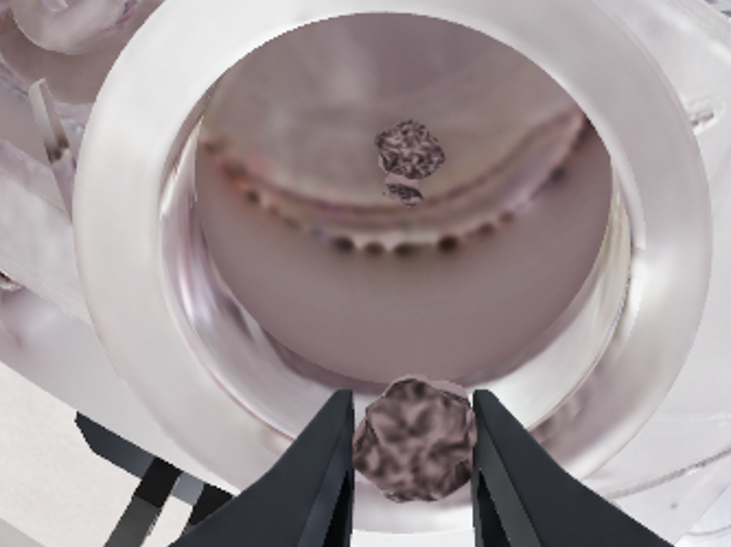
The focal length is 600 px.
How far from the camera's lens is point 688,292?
0.460ft

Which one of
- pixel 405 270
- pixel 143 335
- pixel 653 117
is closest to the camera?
pixel 653 117

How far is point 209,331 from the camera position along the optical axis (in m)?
0.206

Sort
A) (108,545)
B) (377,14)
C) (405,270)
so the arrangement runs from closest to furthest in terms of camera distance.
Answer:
(377,14) → (405,270) → (108,545)

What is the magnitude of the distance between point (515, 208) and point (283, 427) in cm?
12.2

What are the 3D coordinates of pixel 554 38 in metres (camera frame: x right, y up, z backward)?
(0.043, 0.052, -0.123)

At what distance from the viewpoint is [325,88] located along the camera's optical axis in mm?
223

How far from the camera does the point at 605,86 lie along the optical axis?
0.126 meters

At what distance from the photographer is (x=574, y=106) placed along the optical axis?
0.216m

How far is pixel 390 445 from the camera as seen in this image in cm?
9.9

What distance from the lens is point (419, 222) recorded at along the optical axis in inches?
9.40

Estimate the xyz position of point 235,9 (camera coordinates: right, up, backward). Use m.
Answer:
(-0.030, 0.059, -0.125)

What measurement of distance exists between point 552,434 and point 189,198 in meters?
0.160

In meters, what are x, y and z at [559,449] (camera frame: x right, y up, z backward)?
(0.055, -0.052, -0.163)

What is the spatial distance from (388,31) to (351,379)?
14.7 centimetres

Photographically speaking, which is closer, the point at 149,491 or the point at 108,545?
the point at 108,545

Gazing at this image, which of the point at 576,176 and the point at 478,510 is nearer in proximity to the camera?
the point at 478,510

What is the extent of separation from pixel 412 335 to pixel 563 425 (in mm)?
103

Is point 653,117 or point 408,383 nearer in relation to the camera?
point 408,383

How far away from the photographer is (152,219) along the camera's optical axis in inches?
5.99

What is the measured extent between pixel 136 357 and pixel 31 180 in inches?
7.85

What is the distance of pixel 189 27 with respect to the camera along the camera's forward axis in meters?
0.126

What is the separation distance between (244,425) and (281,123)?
11.8cm
